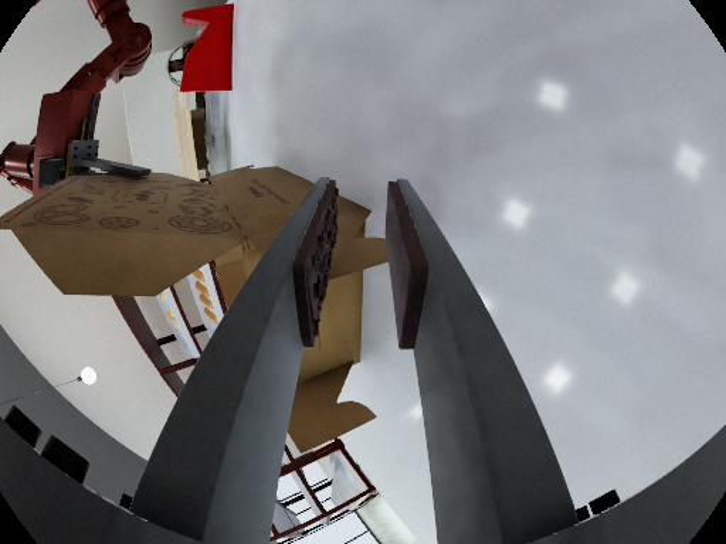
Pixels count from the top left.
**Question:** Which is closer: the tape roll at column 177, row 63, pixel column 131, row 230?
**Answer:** pixel column 131, row 230

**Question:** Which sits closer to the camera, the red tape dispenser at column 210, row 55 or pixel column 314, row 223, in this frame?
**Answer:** pixel column 314, row 223

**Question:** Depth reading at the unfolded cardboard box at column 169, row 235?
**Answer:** approximately 10.8 cm

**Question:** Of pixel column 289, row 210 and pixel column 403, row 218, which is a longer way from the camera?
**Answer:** pixel column 289, row 210

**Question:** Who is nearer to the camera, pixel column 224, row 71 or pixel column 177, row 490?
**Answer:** pixel column 177, row 490

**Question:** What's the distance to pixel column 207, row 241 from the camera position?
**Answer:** approximately 11.5 cm

